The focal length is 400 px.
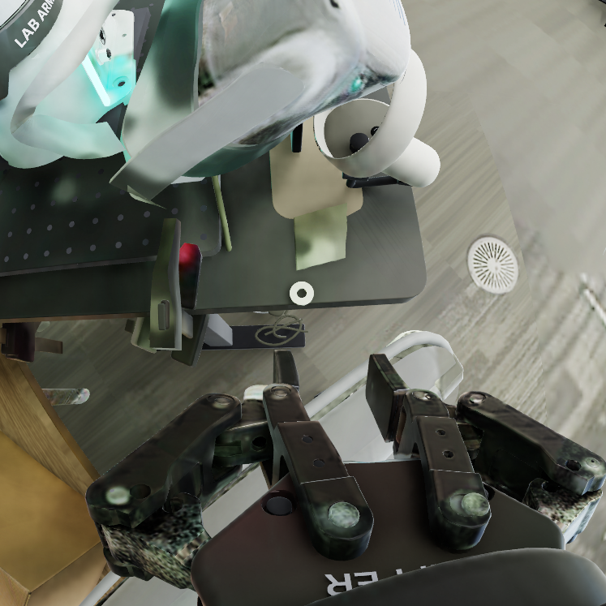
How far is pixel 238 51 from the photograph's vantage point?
139 mm

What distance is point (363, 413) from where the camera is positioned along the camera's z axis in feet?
0.782

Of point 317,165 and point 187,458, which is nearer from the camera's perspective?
point 187,458

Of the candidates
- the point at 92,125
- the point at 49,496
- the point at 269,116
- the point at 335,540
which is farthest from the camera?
the point at 49,496

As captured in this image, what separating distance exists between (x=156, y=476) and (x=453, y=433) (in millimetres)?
74

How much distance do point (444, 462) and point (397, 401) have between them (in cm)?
5.0

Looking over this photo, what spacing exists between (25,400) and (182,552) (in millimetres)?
655

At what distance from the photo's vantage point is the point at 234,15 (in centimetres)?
13.0

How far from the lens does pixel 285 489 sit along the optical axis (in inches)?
3.32

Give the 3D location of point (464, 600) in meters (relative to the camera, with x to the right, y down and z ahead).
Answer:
(0.018, 0.031, 0.032)

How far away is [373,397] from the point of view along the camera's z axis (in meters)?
0.157

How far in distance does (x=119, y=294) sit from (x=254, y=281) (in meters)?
0.117

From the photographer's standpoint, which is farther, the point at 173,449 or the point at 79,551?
the point at 79,551

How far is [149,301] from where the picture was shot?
0.312m

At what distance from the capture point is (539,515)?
0.238ft

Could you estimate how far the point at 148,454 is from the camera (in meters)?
0.088

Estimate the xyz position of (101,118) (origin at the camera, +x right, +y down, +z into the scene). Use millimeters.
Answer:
(-178, -168, 297)
